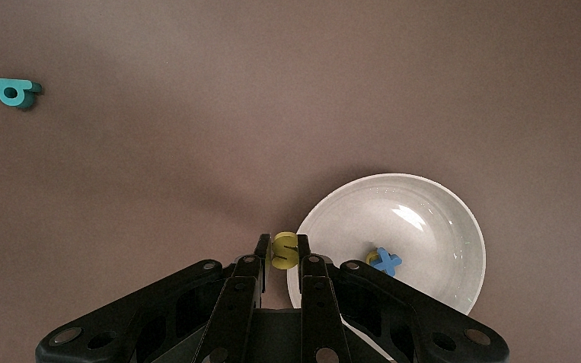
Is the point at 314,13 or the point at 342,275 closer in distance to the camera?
the point at 342,275

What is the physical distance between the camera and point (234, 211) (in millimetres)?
221

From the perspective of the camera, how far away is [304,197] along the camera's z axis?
0.725ft

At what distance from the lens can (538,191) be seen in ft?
0.740

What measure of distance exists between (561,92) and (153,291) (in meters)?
0.386

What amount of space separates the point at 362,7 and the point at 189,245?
301 mm

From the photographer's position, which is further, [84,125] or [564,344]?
[564,344]

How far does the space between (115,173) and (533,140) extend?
44.4cm

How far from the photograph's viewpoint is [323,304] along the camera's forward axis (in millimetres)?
66

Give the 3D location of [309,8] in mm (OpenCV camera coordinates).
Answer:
(19, -167, 198)

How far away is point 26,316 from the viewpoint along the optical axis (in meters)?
0.231

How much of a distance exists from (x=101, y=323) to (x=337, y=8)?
272mm

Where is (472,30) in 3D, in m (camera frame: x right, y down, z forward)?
(0.182, -0.151, 0.204)

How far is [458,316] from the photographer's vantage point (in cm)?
6.4

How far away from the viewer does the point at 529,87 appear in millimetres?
212

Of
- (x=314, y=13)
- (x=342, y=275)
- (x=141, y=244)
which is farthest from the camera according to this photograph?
(x=141, y=244)

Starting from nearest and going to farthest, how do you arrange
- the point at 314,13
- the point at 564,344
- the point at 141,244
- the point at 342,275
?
the point at 342,275 < the point at 314,13 < the point at 141,244 < the point at 564,344

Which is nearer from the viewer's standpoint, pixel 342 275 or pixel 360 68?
pixel 342 275

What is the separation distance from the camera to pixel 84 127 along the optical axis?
0.207 meters

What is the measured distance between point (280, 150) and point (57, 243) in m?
0.261

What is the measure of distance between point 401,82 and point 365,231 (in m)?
0.159

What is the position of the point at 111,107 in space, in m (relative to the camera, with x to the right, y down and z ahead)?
(-0.179, -0.074, 0.206)

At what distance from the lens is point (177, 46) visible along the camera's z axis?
0.656 ft
